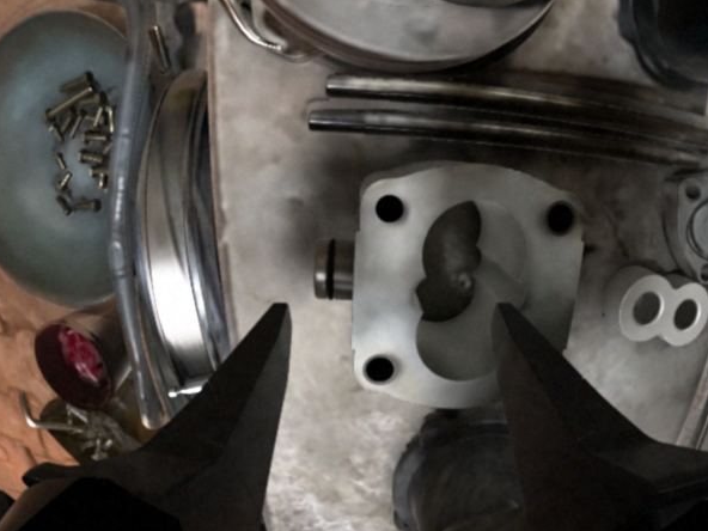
**Between pixel 134,232 and pixel 333,144, which is nearer the lens? Reply in plain English.**
Pixel 333,144, I think.

**how far between the grey pump housing located at 511,240 and pixel 649,159
(Unit: meters) Reply in plain English.**
approx 0.113 metres

**How far apart are the long metal rod located at 638,148 and pixel 414,81 in real space, point to point? (Unit: meters) Reply in plain English.**
Somewhere around 0.130 metres.

**What depth does the camera see the grey pump housing located at 511,240 at? (Unit: meters) Reply in plain English.**
About 0.187 metres.

